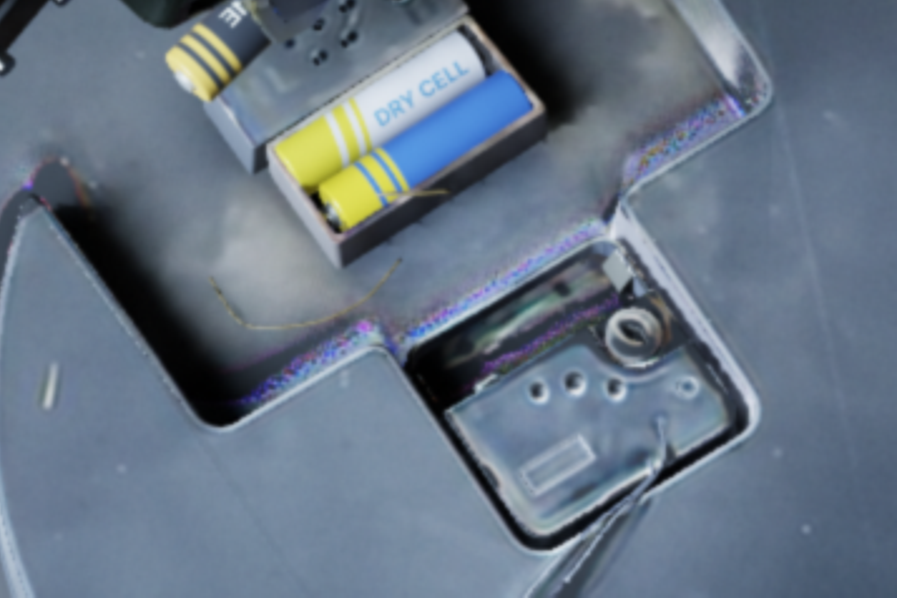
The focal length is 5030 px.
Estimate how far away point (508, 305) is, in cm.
109.2
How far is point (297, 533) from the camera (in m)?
1.059
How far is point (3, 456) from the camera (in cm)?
106.8
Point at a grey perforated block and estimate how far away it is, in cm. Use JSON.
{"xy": [265, 109], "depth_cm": 110.0}
